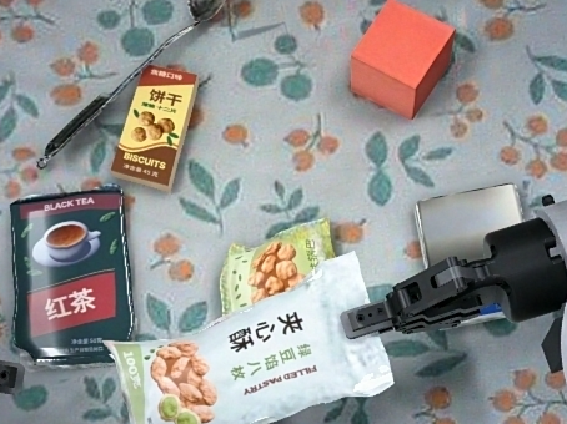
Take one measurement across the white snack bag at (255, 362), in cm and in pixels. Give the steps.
Physical size ~ 17.7 cm
Endpoints: (127, 409), (344, 330)
Size in the image = sqrt((344 - 127)**2 + (409 - 330)**2) = 231 px
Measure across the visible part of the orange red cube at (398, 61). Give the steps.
Physical size ~ 9.7 cm
Endpoints: (378, 103), (423, 13)
Size in the image = sqrt((423 - 378)**2 + (103 - 13)**2) = 101 px
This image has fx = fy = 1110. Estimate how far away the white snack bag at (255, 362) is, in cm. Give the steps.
Depth = focal length * physical size / size in the image = 1110 * 17.7 / 231 = 85.1 cm
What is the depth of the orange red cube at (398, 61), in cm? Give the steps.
Depth = focal length * physical size / size in the image = 1110 * 9.7 / 101 = 106.6 cm
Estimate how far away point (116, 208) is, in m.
1.048
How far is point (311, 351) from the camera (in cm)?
85.9
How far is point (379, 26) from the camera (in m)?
1.043
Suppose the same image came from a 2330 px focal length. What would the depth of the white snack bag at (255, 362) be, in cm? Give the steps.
Depth = focal length * physical size / size in the image = 2330 * 17.7 / 231 = 178.5 cm
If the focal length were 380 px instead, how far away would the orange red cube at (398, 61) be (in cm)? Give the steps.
Depth = focal length * physical size / size in the image = 380 * 9.7 / 101 = 36.5 cm
